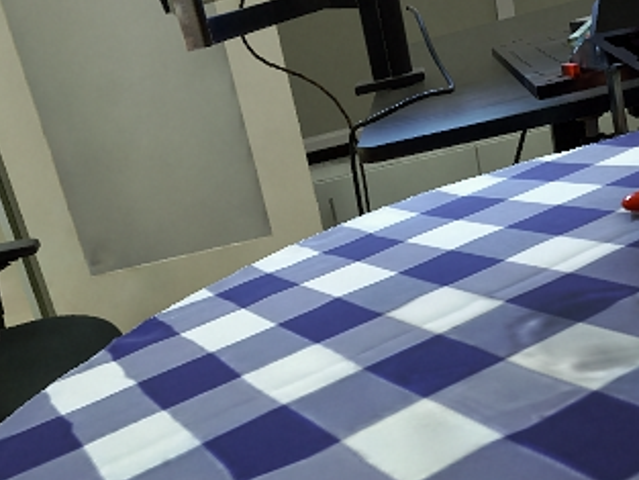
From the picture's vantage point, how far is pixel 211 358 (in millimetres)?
397

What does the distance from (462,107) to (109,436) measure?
0.555 m

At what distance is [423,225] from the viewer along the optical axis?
1.770ft

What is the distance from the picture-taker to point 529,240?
1.520 feet

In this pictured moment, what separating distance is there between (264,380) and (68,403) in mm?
105

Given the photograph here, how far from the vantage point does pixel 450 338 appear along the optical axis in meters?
0.360

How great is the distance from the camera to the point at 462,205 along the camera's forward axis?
1.855 feet

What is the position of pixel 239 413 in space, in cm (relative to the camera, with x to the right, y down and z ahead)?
(-3.4, 7.4, 33.1)

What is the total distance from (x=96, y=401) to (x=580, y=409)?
22.1 centimetres

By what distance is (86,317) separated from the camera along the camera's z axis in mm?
1520

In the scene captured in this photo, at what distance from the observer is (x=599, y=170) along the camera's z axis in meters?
0.569

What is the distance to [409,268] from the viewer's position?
0.463 metres

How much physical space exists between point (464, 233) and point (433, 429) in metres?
0.231

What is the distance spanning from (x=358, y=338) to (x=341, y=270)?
109mm

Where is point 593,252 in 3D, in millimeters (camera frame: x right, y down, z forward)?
(137, 7, 423)

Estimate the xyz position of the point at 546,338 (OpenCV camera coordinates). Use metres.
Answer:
(0.092, 0.041, 0.340)

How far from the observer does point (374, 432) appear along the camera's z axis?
0.965 feet
